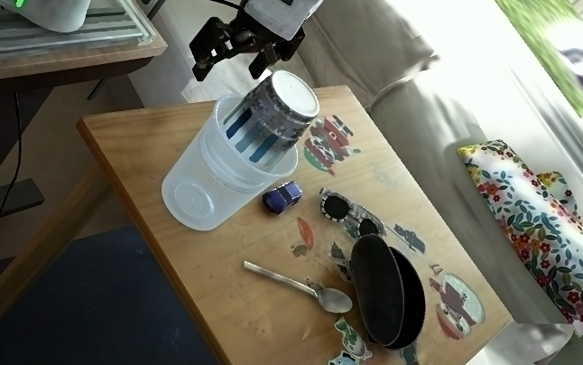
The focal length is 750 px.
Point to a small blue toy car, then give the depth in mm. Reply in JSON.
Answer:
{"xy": [274, 201], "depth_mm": 997}

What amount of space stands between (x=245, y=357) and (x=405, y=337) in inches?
10.80

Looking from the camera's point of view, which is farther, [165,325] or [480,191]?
[480,191]

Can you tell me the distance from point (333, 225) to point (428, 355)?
0.226m

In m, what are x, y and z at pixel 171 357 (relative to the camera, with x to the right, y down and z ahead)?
(-0.233, 0.338, 1.440)

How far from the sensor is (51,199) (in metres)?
2.003

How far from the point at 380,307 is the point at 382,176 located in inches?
13.91

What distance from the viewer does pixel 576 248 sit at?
2.127 metres

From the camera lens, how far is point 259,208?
0.994m

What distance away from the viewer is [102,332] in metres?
1.375

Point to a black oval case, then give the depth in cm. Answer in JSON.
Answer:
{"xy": [384, 288], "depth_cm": 95.1}

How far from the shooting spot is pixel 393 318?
938 millimetres

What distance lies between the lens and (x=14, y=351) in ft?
4.081

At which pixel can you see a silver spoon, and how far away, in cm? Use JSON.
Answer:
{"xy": [336, 297], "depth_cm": 97.2}

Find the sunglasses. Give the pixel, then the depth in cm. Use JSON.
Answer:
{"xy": [330, 201], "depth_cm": 108.4}

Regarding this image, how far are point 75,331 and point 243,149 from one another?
699 millimetres

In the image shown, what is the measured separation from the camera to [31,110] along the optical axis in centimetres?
144.0

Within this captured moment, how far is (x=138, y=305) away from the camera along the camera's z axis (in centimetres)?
146.3

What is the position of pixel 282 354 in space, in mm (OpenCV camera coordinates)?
(-11, 199, 862)

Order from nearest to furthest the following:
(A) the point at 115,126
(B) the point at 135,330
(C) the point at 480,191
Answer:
1. (A) the point at 115,126
2. (B) the point at 135,330
3. (C) the point at 480,191

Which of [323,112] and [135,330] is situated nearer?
[323,112]

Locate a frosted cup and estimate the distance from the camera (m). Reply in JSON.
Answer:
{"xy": [198, 197], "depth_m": 0.847}
